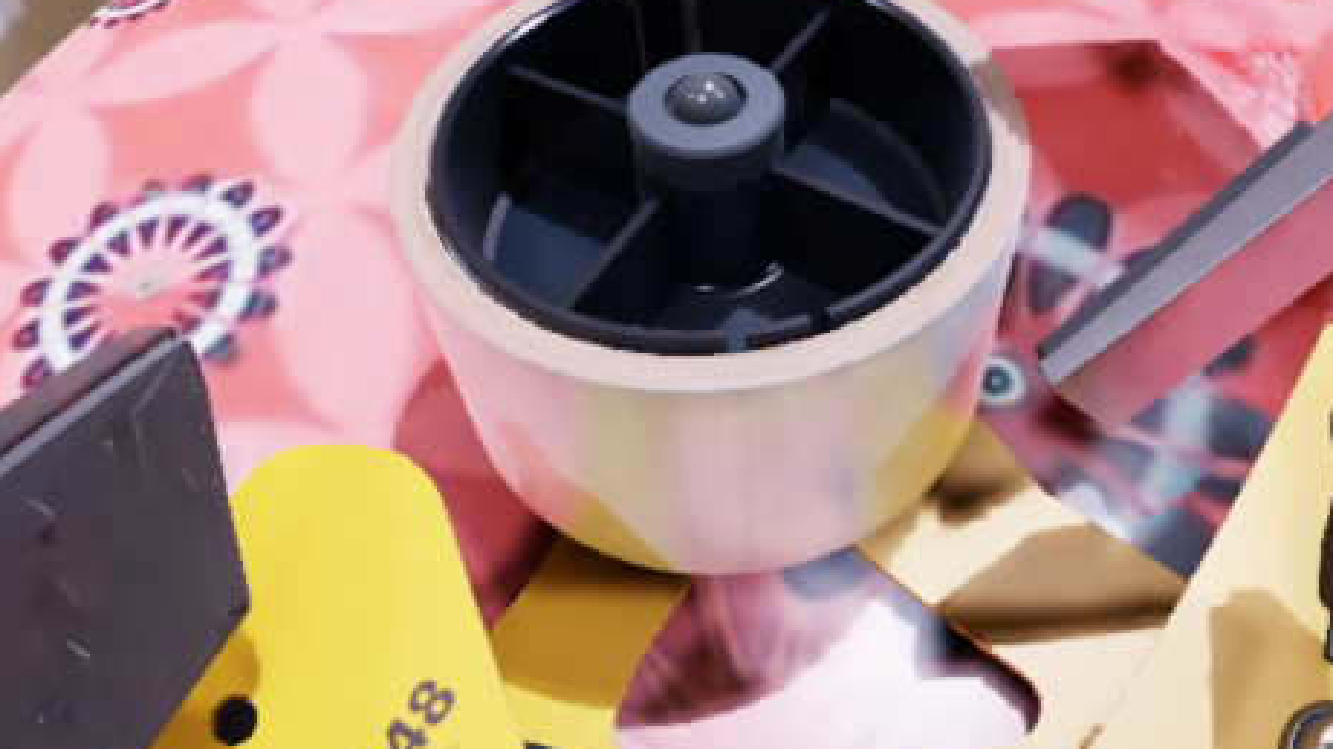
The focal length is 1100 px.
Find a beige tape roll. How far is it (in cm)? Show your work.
Pixel: (915, 380)
Opposite edges: (387, 180), (997, 324)
Size in pixels = √((997 − 387)² + (324 − 180)²) = 627 px
Real size ≈ 8.1 cm
Distance = focal length × real size ÷ size in pixels = 1100 × 8.1 ÷ 627 = 14.2 cm
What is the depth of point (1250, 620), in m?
0.089
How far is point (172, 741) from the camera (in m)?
0.086
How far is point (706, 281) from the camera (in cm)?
15.2
